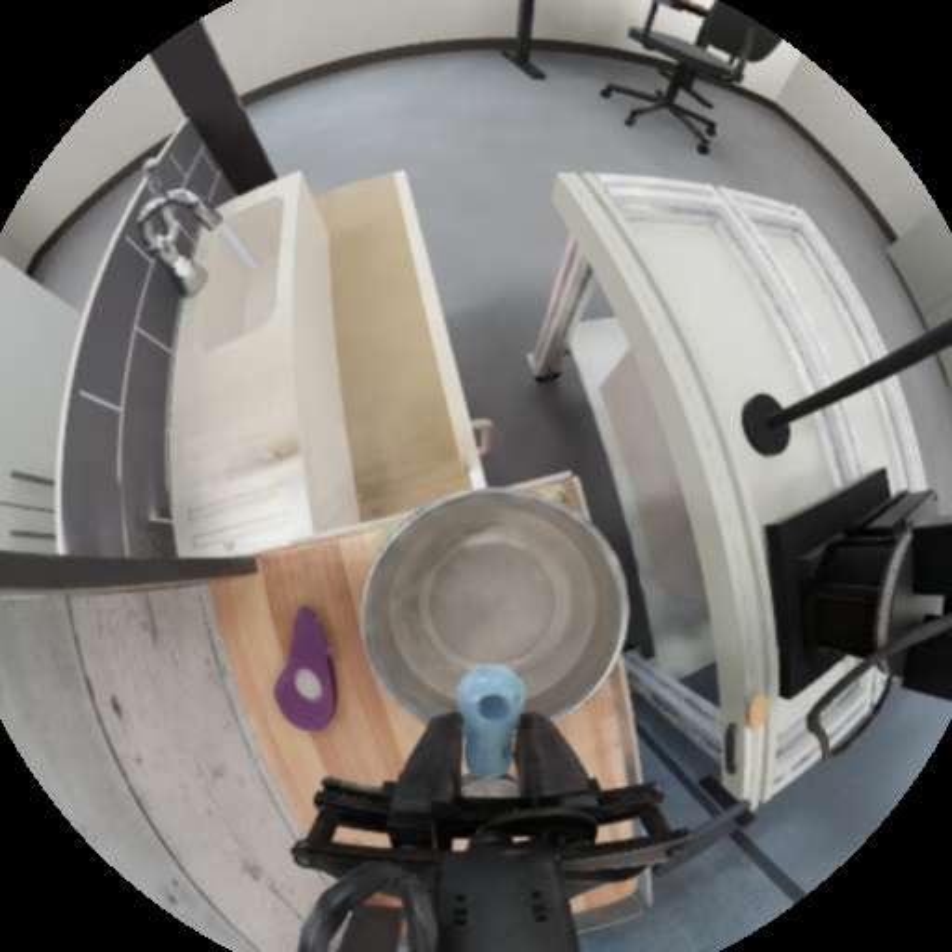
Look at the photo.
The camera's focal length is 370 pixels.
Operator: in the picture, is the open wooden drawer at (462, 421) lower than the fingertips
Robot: No.
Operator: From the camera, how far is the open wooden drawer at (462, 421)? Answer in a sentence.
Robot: The open wooden drawer at (462, 421) has a depth from the camera of 0.302 m.
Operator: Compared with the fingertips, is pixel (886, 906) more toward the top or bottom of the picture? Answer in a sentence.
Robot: Pixel (886, 906) is nearer the bottom of the picture than the fingertips.
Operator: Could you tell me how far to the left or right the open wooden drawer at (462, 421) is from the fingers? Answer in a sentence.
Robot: Seen from the wrist camera, the open wooden drawer at (462, 421) is offset from the fingertips by 0.017 m left.
